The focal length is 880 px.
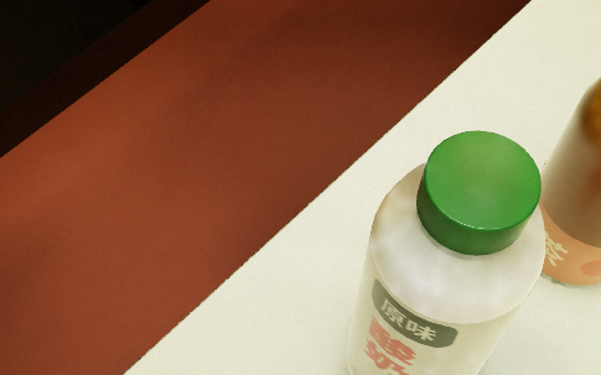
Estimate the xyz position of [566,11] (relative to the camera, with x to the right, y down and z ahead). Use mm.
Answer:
(172, -114, 569)

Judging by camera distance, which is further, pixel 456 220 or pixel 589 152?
pixel 589 152

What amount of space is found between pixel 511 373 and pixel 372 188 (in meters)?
0.127

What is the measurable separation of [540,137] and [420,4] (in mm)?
380

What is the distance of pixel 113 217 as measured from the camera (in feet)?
2.473

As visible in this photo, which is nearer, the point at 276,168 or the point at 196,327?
the point at 196,327

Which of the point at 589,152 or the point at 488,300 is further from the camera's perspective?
the point at 589,152

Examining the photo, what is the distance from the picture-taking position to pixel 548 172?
1.410ft

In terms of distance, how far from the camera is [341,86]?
82.1 cm

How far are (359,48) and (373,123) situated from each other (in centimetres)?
8.5

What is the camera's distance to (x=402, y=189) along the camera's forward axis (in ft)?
1.065

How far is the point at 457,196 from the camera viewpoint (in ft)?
0.952

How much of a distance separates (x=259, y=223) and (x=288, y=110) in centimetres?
11.8

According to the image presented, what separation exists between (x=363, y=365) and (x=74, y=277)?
0.384 metres

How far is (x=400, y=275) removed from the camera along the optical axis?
0.317 metres

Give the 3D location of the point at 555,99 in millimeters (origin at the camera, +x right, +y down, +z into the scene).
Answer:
(155, -54, 535)

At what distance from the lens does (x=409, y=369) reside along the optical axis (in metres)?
0.372

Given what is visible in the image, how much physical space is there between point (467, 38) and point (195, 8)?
10.53 inches

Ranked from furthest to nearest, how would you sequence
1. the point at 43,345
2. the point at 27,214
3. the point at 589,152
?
1. the point at 27,214
2. the point at 43,345
3. the point at 589,152

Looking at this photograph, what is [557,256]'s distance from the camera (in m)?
0.453

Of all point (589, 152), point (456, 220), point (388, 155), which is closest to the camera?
point (456, 220)

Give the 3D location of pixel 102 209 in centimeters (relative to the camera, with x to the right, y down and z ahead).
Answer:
(-17.0, 1.9, 75.7)

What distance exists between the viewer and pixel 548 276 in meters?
0.479
